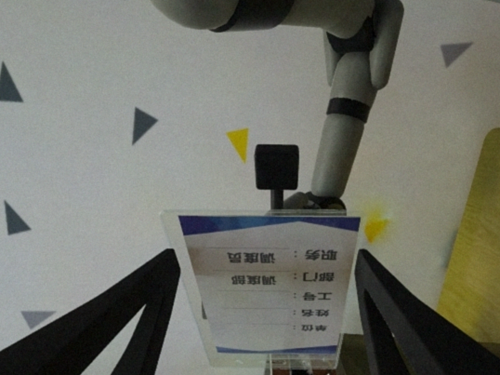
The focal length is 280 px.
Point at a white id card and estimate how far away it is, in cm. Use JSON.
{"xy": [232, 281], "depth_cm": 12.0}
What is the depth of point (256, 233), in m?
0.105
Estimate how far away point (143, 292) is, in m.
0.088
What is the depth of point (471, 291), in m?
0.560
